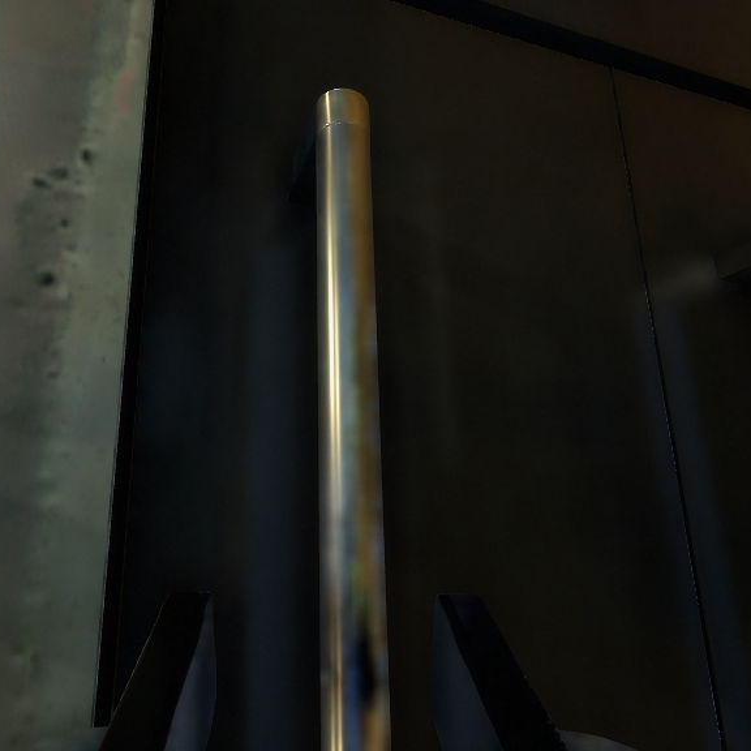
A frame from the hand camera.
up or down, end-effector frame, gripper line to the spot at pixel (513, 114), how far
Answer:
In the wrist camera image, the vertical offset of the spot at pixel (513, 114) from the gripper's pointing line is 108 millimetres up.
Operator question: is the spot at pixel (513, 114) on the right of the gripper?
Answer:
yes
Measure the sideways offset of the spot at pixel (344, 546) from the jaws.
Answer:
In the left-right direction, the spot at pixel (344, 546) is displaced from the claw by 4 millimetres to the right.
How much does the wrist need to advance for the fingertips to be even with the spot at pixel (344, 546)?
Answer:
Measured along the approach axis, the fingertips are short of the spot at pixel (344, 546) by 5 millimetres.
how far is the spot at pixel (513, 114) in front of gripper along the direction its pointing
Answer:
Along where the gripper points, the separation between its tips and the spot at pixel (513, 114) is 113 millimetres.
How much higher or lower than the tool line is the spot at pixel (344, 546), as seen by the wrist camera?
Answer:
The up/down move of the end effector in its own frame that lines it up with the spot at pixel (344, 546) is 14 millimetres up.
